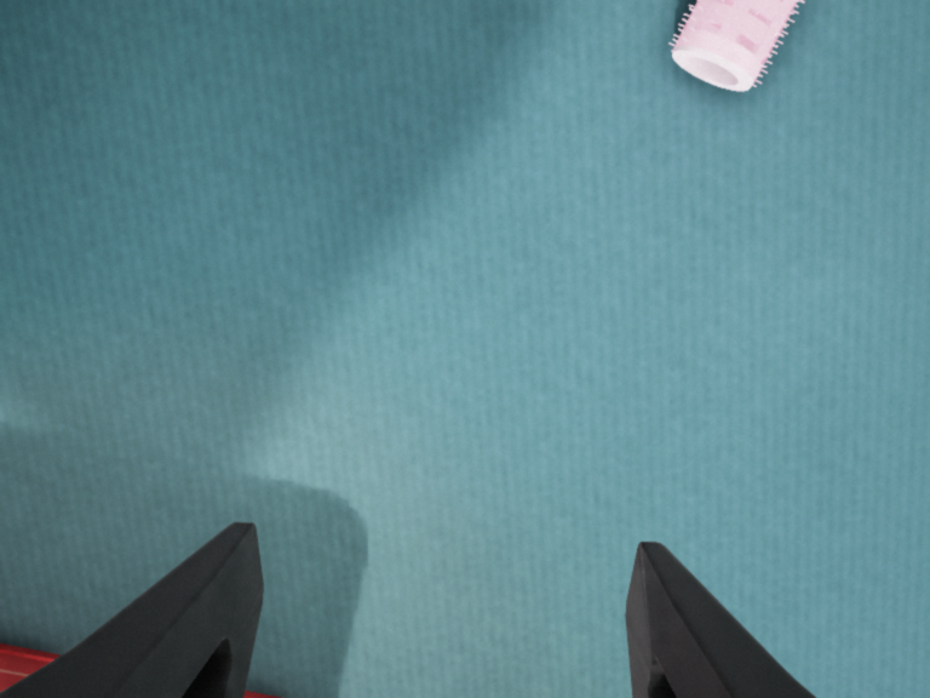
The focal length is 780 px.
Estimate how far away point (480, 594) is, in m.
0.220
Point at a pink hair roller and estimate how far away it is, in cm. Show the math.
Position in the image: (712, 51)
Edge pixels: (689, 7), (777, 53)
Size in pixels = √((777 - 689)² + (53 - 7)²) = 99 px
Physical size ≈ 2.3 cm
Depth = focal length × physical size / size in pixels = 780 × 2.3 / 99 = 18.1 cm
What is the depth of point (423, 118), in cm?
19.6
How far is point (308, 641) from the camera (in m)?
0.223
